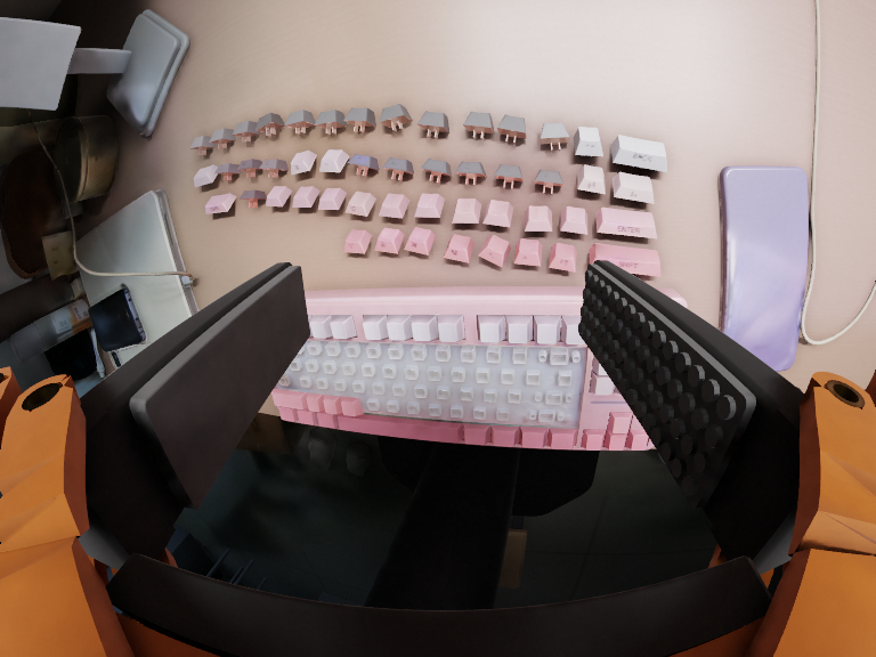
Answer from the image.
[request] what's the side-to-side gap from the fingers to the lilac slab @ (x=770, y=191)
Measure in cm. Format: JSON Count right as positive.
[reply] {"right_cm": 22.7}
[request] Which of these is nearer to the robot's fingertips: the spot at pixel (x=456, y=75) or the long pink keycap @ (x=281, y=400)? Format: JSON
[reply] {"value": "spot at pixel (x=456, y=75)"}
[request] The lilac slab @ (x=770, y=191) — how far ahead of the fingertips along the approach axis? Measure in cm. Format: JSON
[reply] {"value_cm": 10.3}
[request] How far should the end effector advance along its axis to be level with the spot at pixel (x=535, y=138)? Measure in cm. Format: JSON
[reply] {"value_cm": 15.6}
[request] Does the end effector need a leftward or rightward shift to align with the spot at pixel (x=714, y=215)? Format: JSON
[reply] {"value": "right"}
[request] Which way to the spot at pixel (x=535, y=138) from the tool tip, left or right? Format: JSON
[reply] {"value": "right"}
